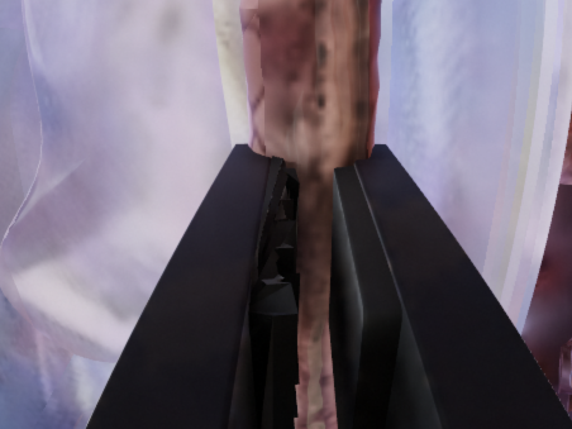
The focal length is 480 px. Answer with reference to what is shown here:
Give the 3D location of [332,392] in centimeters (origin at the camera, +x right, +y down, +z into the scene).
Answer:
(0.9, 3.4, 8.7)

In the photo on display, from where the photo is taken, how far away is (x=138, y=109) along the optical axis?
97mm

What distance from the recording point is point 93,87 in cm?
9.3

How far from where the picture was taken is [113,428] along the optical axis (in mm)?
23

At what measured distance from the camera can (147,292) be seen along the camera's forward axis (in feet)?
0.386

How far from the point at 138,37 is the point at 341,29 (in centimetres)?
5.0

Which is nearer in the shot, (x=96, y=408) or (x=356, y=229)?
(x=96, y=408)

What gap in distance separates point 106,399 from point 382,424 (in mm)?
26

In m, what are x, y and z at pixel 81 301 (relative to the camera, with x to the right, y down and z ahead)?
(-0.055, 0.022, 0.118)

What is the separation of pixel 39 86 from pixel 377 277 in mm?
91

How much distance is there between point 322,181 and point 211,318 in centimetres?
3.9

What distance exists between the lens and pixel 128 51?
0.297 ft

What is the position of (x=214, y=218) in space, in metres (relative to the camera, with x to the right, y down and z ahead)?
(-0.007, 0.000, 0.050)

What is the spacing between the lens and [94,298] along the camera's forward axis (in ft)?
0.384

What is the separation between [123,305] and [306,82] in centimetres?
8.3

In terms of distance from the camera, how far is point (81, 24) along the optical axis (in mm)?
88

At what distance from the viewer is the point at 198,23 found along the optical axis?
0.305ft

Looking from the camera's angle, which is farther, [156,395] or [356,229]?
[356,229]

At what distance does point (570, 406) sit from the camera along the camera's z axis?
0.447 ft

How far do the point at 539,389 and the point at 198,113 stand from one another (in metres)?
0.090
